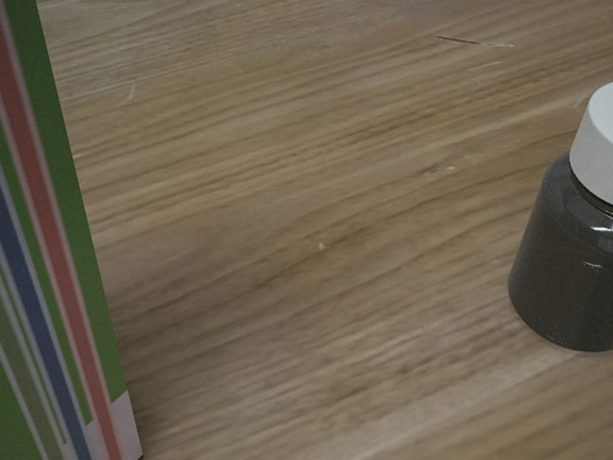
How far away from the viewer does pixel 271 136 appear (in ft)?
1.06

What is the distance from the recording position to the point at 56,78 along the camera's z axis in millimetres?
346

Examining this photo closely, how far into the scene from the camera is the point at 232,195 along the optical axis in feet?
0.98

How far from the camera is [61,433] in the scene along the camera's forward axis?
0.597ft

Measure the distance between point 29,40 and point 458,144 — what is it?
9.10 inches

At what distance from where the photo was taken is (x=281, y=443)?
0.745 ft

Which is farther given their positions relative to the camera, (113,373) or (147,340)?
(147,340)

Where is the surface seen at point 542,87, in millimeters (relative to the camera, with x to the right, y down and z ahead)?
(109, -66, 355)

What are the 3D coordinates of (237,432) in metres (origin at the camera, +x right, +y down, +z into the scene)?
(-0.020, 0.060, 0.229)

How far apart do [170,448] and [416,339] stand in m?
0.09

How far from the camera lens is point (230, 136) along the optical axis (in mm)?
322

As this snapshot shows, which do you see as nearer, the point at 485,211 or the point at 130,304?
the point at 130,304

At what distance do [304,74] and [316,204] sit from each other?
86mm

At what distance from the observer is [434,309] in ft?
0.86

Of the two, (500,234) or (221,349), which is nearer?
(221,349)

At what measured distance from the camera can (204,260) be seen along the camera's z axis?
275 mm

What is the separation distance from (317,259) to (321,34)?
0.15 metres
